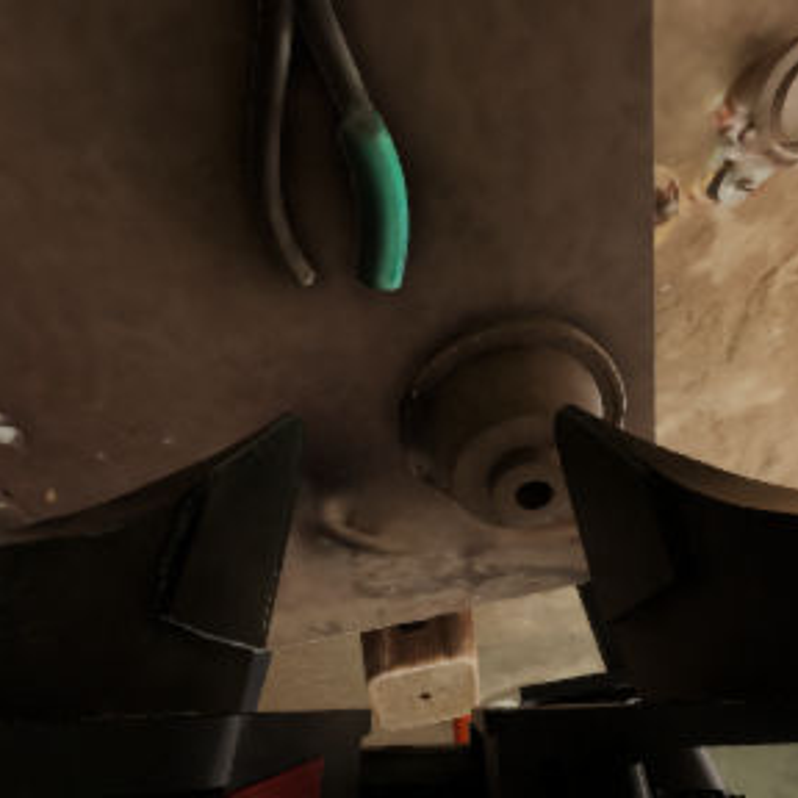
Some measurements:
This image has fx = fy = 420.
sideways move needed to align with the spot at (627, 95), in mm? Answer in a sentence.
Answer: The side offset from the fingertips to the spot at (627, 95) works out to 74 mm to the right.
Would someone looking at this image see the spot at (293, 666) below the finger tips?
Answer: Yes.
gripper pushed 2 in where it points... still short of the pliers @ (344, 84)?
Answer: yes
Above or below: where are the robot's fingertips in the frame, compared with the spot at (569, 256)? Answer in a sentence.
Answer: The robot's fingertips appear below the spot at (569, 256) in the frame.
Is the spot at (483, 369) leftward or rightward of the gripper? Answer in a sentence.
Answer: In this image, the spot at (483, 369) sits on the gripper's right.
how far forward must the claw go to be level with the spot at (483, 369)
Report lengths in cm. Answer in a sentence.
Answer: For the fingertips to be even with the spot at (483, 369), the arm must advance 3.9 cm.
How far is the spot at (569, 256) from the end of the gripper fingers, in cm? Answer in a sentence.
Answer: The spot at (569, 256) is located 9.5 cm from the end effector's fingertips.
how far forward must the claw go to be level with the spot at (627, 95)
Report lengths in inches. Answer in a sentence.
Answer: Moving straight along its axis, the tool tip reaches the level of the spot at (627, 95) after 3.7 in.
